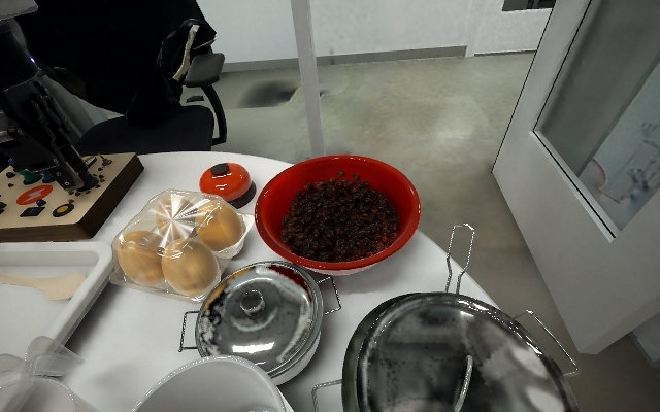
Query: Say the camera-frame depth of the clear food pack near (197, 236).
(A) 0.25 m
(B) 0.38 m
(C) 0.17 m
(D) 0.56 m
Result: A
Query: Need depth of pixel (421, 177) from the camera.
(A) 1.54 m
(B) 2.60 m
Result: A
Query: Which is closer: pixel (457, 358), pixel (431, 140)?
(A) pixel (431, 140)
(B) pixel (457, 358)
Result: B
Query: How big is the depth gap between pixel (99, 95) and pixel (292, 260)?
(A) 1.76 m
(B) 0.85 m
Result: B
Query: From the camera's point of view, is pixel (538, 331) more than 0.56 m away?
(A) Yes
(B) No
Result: A
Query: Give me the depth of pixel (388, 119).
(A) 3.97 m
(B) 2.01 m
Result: B
